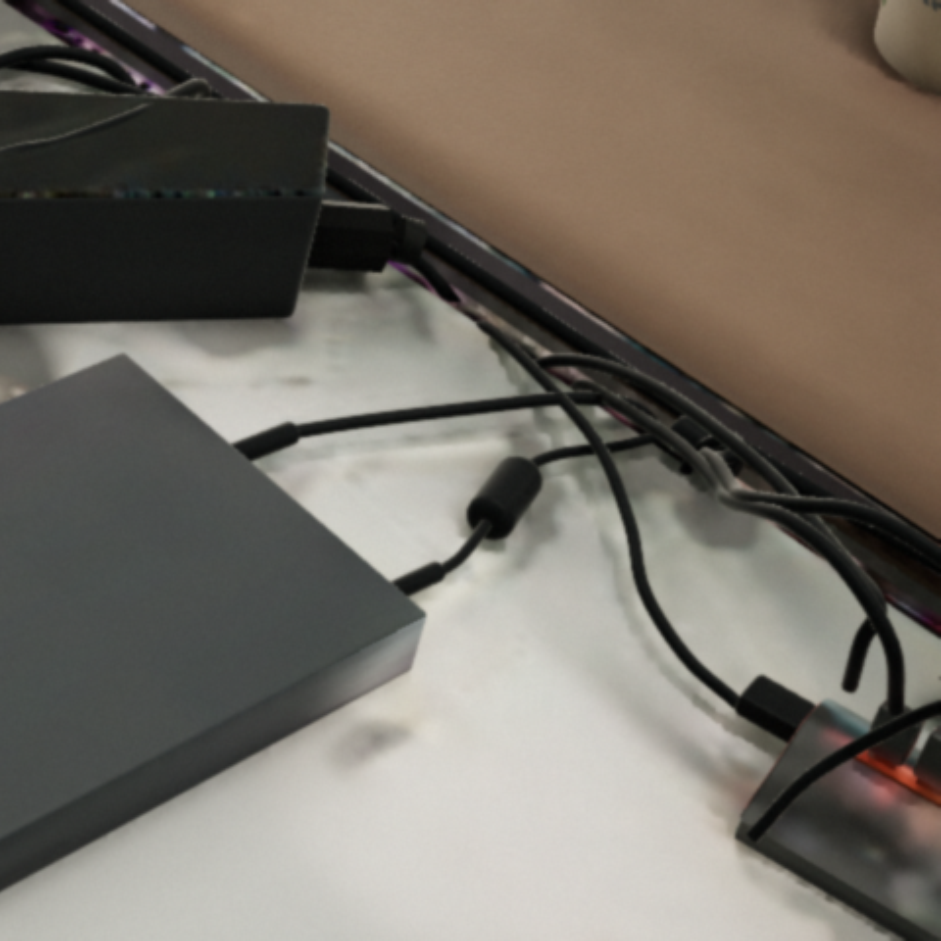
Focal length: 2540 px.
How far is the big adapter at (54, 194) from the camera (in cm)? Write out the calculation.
Physical size ≈ 8.1 cm
Edge pixels: (54, 92), (54, 323)
Apparent size = 323 - 92 = 231 px
Distance from the camera = focal length · physical size / apparent size = 2540 · 8.1 / 231 = 89.1 cm
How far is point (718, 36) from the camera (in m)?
1.089
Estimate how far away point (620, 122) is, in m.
1.020
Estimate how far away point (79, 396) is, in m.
0.800
